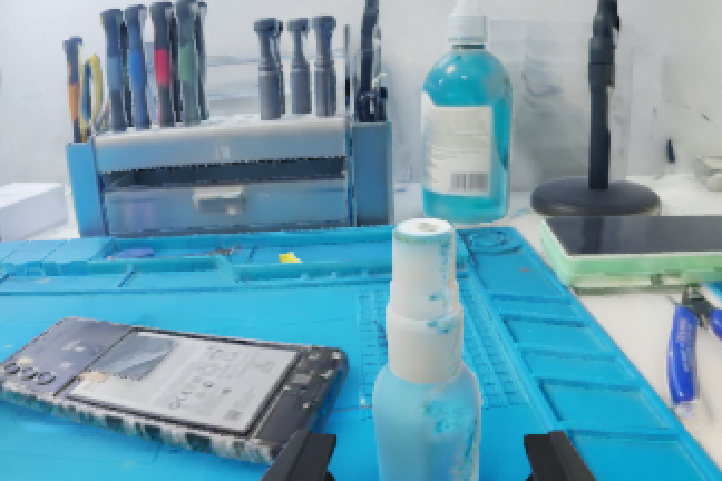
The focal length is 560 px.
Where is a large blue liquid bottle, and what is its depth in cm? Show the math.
Pixel: (471, 134)
Endpoints: (467, 44), (467, 224)
Size in the image = 224 − 44 = 180 px
Real size ≈ 14.0 cm
Distance = focal length × real size ÷ size in the image = 560 × 14.0 ÷ 180 = 43.6 cm
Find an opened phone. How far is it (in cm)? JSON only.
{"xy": [226, 375], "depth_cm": 21.9}
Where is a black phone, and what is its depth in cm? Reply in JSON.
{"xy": [671, 237], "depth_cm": 33.9}
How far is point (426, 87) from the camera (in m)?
0.432
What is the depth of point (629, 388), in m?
0.220
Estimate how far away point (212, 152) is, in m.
0.383
